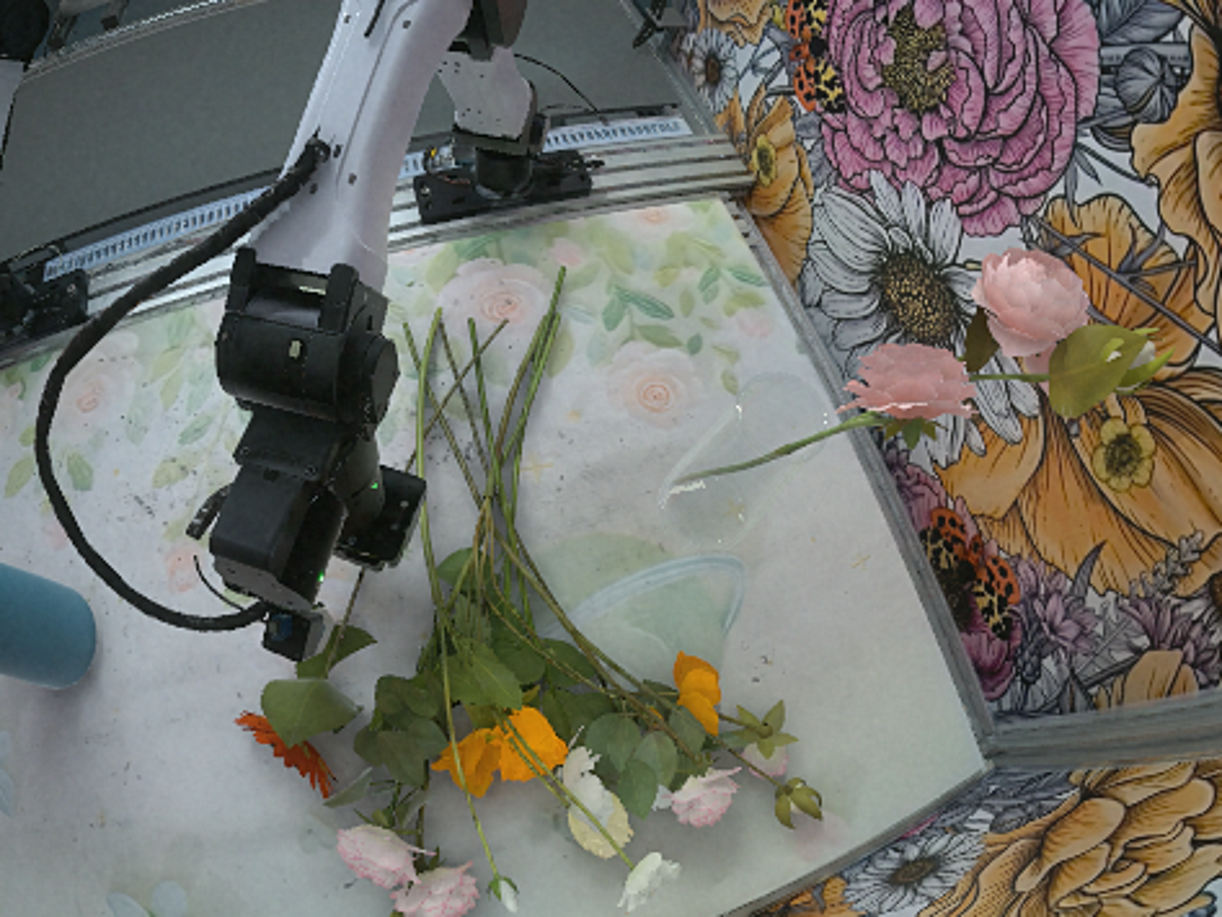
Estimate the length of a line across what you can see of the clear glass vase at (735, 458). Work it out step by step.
Real span ~ 6.9 cm
Edge pixels: (705, 431), (777, 495)
Apparent span = sqrt((777 - 705)**2 + (495 - 431)**2) = 96 px
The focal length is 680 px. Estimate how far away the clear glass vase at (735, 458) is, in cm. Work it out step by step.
Distance = focal length * real span / apparent span = 680 * 6.9 / 96 = 48.9 cm
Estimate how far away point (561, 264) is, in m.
0.70
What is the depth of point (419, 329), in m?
0.64
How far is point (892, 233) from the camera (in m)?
0.61
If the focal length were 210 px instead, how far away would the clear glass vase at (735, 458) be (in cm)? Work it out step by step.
Distance = focal length * real span / apparent span = 210 * 6.9 / 96 = 15.1 cm
